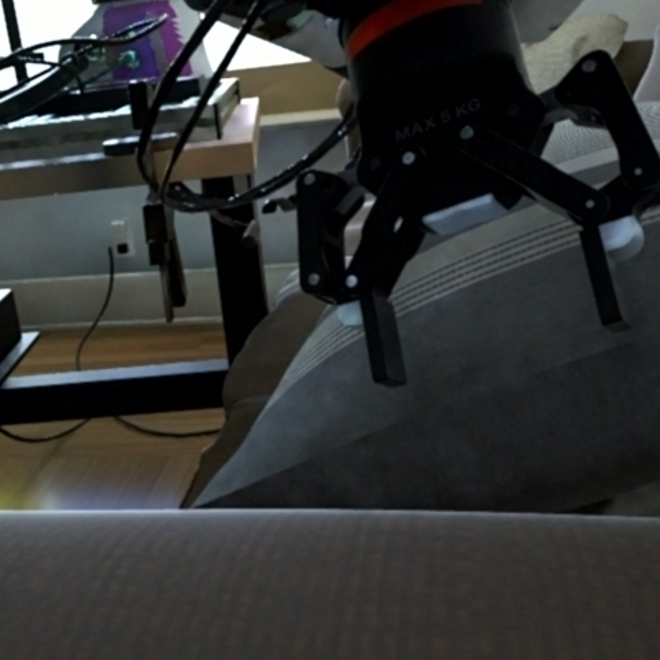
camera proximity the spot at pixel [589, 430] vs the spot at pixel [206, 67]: The spot at pixel [589, 430].
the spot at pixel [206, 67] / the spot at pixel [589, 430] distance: 82 cm.
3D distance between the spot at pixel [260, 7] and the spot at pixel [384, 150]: 11 cm.
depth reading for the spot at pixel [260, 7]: 28 cm.
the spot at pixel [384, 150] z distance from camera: 37 cm.
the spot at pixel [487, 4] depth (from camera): 35 cm.
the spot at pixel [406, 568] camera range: 16 cm.
